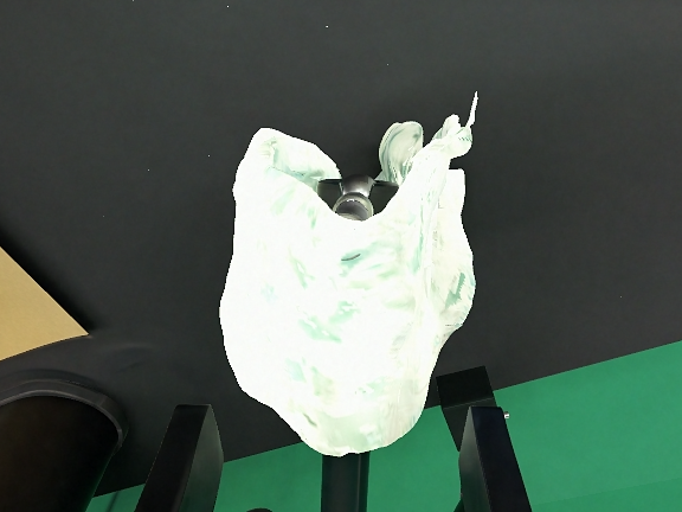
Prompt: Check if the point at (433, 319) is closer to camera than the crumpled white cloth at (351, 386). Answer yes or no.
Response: No.

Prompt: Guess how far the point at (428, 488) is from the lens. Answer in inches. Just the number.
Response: 19.4

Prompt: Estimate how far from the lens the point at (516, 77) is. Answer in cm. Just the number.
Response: 28.3

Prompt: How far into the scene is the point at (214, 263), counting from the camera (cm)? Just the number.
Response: 36.5

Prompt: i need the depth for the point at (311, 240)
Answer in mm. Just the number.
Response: 134

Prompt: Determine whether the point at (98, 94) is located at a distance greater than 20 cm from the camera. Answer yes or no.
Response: Yes.

